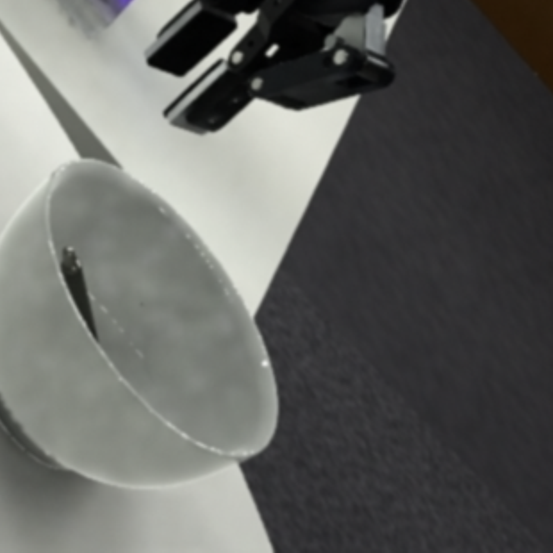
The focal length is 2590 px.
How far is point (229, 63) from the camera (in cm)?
106.0
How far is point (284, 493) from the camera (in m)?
3.039
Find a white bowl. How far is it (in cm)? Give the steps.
Location: (40, 361)
Endpoints: (2, 232), (235, 465)
Size in the image = √((235 - 2)² + (465 - 232)²) = 330 px
Physical size ≈ 14.2 cm
Depth = focal length × physical size / size in the image = 2590 × 14.2 / 330 = 111.4 cm
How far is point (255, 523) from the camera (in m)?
1.282
